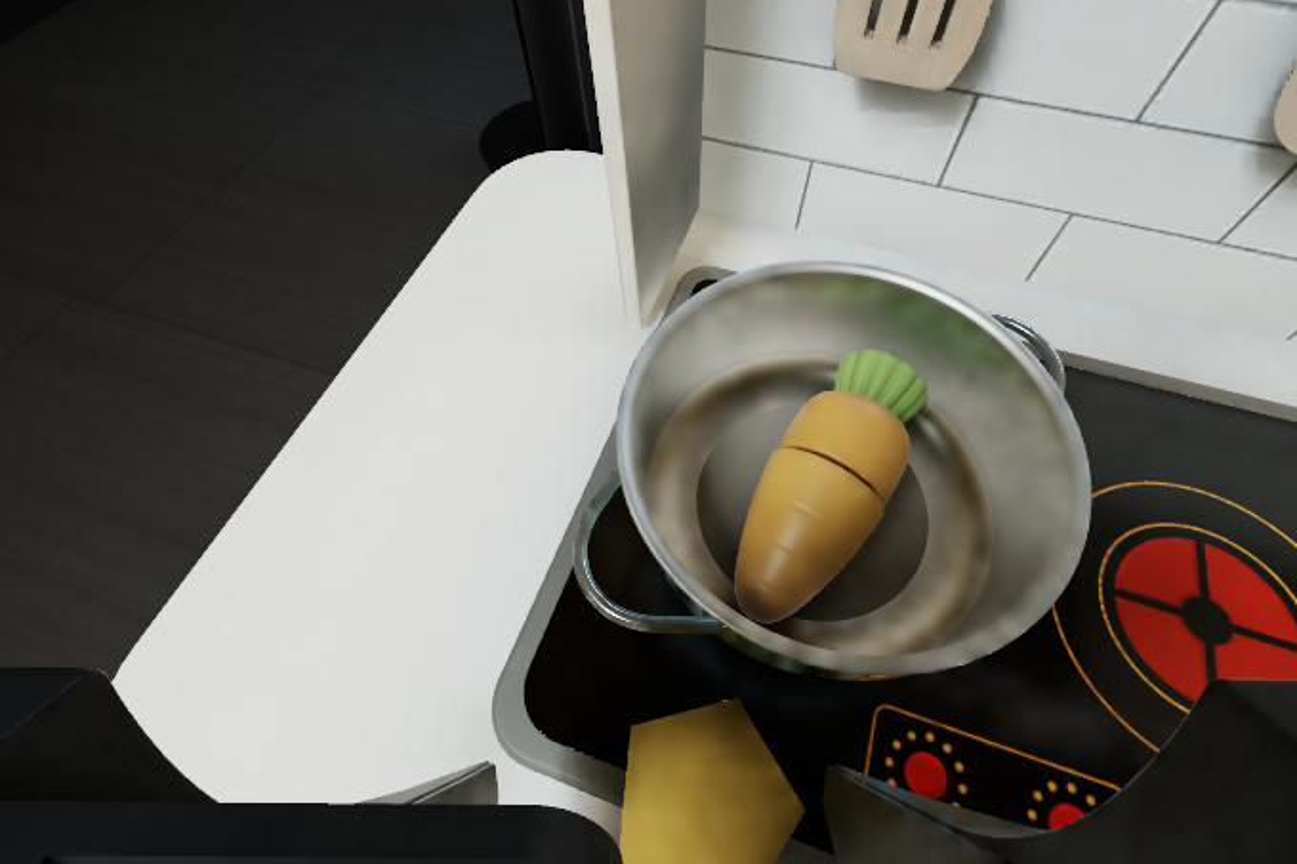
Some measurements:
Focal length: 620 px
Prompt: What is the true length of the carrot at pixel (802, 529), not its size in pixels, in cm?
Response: 4.9 centimeters

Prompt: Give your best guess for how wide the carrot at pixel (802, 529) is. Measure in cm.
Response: 3.0 centimeters

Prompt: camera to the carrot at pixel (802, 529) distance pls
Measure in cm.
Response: 16.9 centimeters

